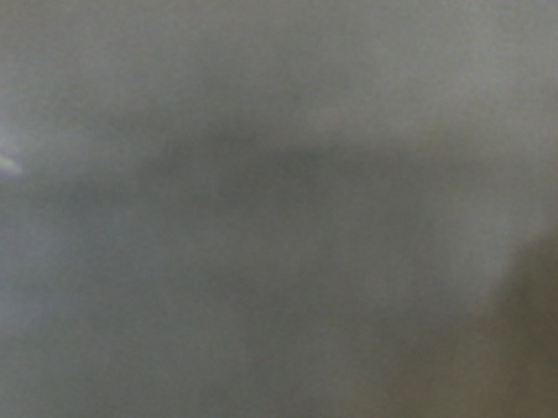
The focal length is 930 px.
the spot at [497, 158] camera range:
168mm
spatial distance the spot at [236, 215] to the spot at [182, 27]:
35mm
the spot at [359, 233] camera distance:
172mm
direct distance the spot at [269, 111]–the spot at [497, 158]:
43mm
distance camera to the spot at [269, 111]:
168mm
distance between the spot at [359, 233] and the spot at [429, 83]:
30mm
the spot at [182, 27] depth (from camera):
166mm
